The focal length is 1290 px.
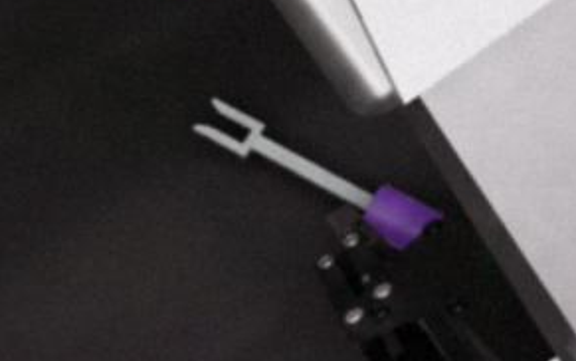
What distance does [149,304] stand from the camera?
441 mm

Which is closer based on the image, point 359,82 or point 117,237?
point 359,82

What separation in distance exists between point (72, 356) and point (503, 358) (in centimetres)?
19.1

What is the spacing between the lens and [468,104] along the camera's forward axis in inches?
8.33

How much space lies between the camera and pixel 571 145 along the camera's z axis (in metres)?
0.22

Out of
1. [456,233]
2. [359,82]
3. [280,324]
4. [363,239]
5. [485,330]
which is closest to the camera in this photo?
[359,82]

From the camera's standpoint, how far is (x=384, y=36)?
0.21 m

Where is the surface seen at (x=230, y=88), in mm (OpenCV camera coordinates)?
(-21, -34, 469)

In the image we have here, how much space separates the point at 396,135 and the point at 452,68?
24.9 centimetres

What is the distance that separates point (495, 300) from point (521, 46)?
11.2 cm

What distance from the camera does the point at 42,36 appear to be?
1.584 feet

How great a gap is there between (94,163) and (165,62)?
0.05 m

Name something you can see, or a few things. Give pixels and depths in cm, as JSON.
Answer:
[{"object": "fork", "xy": [404, 221], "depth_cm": 42.9}]

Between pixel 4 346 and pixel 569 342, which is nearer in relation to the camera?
pixel 569 342

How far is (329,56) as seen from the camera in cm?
21.6

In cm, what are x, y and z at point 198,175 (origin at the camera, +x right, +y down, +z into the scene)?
(-3.2, -0.2, 45.8)

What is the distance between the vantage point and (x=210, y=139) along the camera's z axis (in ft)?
1.49

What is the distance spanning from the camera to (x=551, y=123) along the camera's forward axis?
0.21 metres
